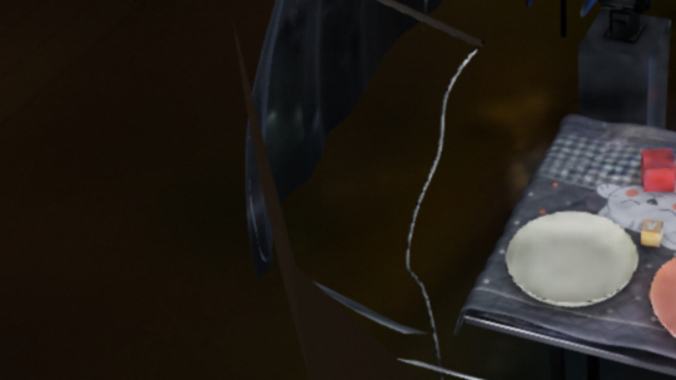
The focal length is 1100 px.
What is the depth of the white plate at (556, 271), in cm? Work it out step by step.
Real size ≈ 19.9 cm
Edges: (505, 258), (638, 258)
Apparent size = 638 - 505 = 133 px
Depth = focal length * real size / apparent size = 1100 * 19.9 / 133 = 164.6 cm
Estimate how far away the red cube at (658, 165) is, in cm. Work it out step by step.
Real size ≈ 6.9 cm
Edges: (658, 149), (658, 191)
Apparent size = 191 - 149 = 42 px
Depth = focal length * real size / apparent size = 1100 * 6.9 / 42 = 180.7 cm
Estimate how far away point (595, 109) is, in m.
2.205
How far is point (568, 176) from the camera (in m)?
1.836
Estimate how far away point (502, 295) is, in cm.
165.6
